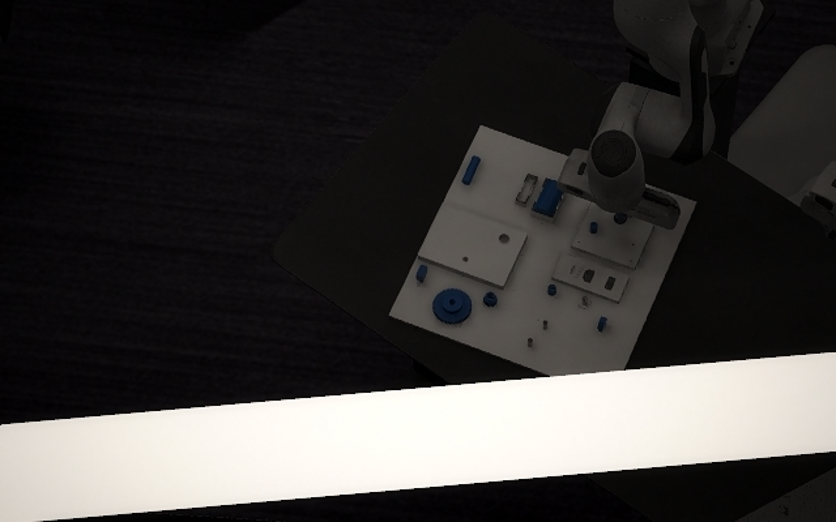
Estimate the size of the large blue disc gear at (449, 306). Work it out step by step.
Actual span ≈ 6.2 cm
Endpoints: (432, 306), (471, 306)
Span in the image = 471 − 432 = 39 px
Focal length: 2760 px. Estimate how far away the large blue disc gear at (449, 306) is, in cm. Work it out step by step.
Distance = focal length × actual span ÷ span in the image = 2760 × 6.2 ÷ 39 = 438.8 cm
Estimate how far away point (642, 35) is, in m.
4.073
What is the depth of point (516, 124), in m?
4.600
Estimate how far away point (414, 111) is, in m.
4.617
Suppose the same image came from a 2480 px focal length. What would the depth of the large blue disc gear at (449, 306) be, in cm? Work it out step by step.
Distance = focal length × actual span ÷ span in the image = 2480 × 6.2 ÷ 39 = 394.3 cm
